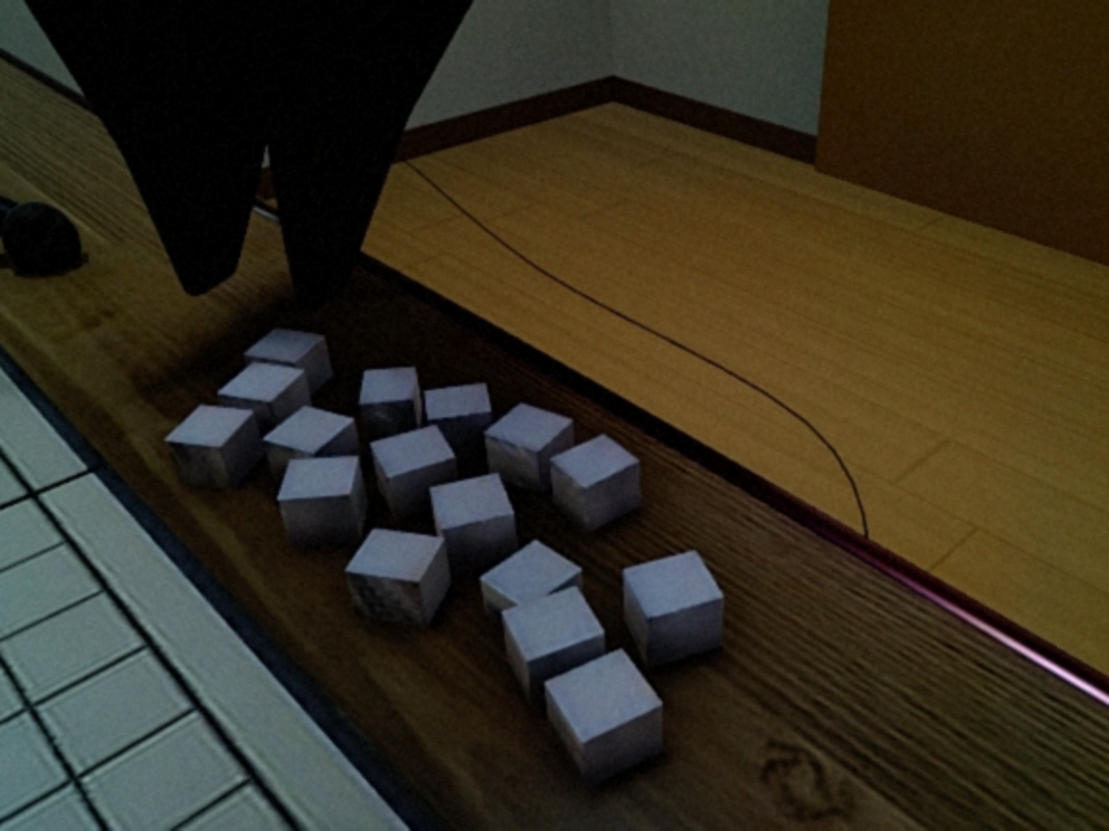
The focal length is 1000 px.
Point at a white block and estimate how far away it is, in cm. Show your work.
Position in the image: (208, 453)
Endpoints: (211, 486), (219, 408)
Size in the image = sqrt((219 - 211)^2 + (486 - 408)^2) = 78 px
True size ≈ 1.4 cm
Depth = focal length * true size / size in the image = 1000 * 1.4 / 78 = 17.9 cm
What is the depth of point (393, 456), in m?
0.170
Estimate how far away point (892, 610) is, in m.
0.154
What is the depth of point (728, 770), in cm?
13.0
